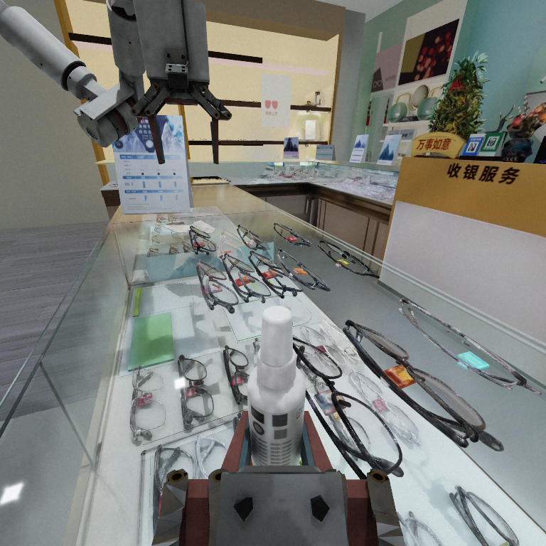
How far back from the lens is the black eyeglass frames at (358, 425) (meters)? 0.18 meters from the camera.
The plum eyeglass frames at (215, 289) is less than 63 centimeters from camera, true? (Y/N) Y.
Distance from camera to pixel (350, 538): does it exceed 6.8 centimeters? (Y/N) Y.
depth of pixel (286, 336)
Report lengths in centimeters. Maybe 12 centimeters.
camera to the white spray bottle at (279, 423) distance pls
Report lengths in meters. The white spray bottle at (279, 423) sits about 0.13 meters away.
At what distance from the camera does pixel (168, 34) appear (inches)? Estimated at 13 inches.
